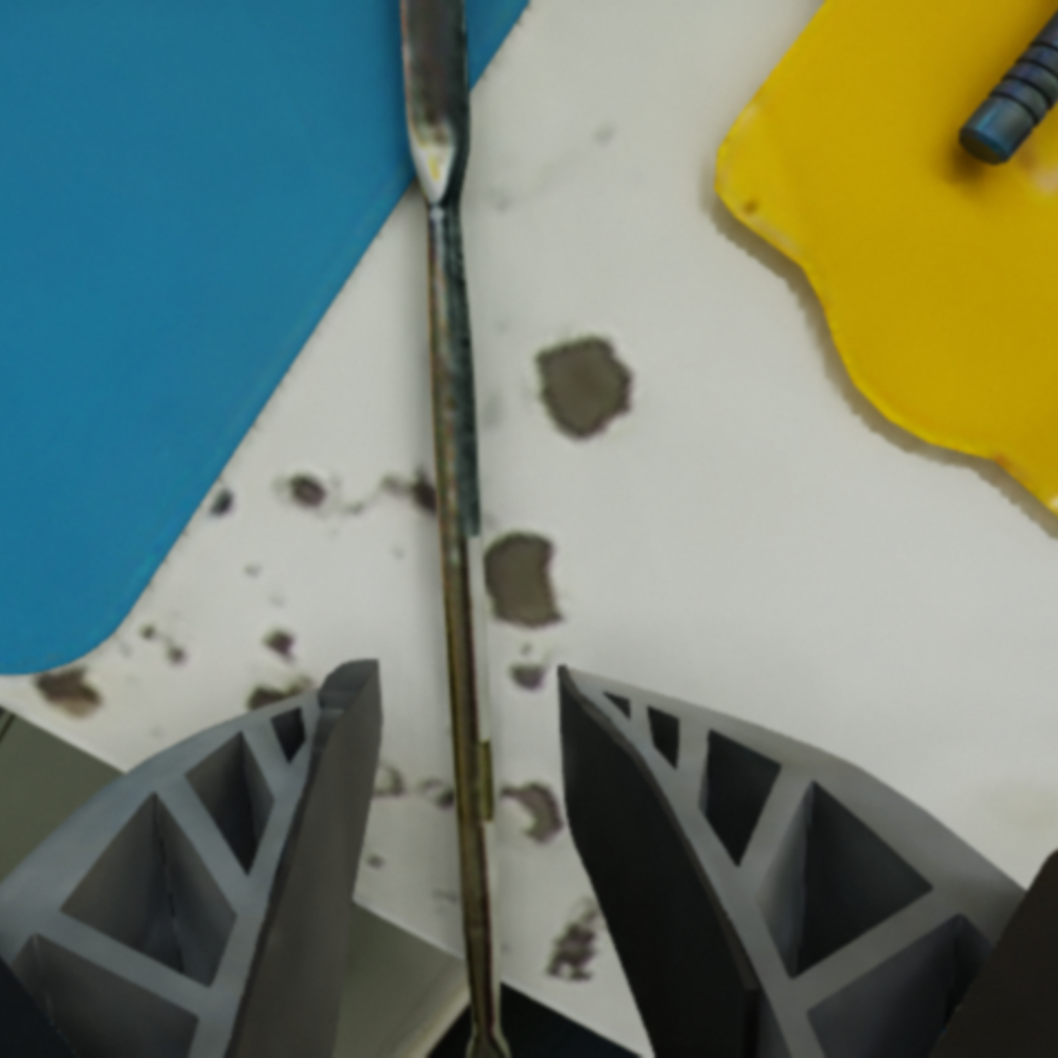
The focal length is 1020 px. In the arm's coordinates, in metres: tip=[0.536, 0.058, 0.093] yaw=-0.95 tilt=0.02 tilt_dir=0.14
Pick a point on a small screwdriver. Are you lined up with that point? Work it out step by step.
Small screwdriver: pixel (1003, 104)
Spot straight below the gripper: (465, 711)
Gap right in the picture ≈ 0.060 m
Gap up in the picture ≈ 0.069 m
Picture right, in the arm's axes = (cos(yaw), sin(yaw)) = (cos(-0.95), sin(-0.95)) = (0.582, -0.813)
Picture up, in the arm's axes = (-sin(yaw), cos(yaw)) = (0.813, 0.582)
Move = gap right × picture right + gap up × picture up = 0.060 × (0.582, -0.813) + 0.069 × (0.813, 0.582) = (0.091, -0.009) m
Target = tip + move = (0.536, 0.058) + (0.091, -0.009) = (0.627, 0.049) m
Distance to move = √(0.091² + (-0.009)²) = 0.091 m
Lined up (within 0.02 m)? 0.091 ≥ 0.02, so no
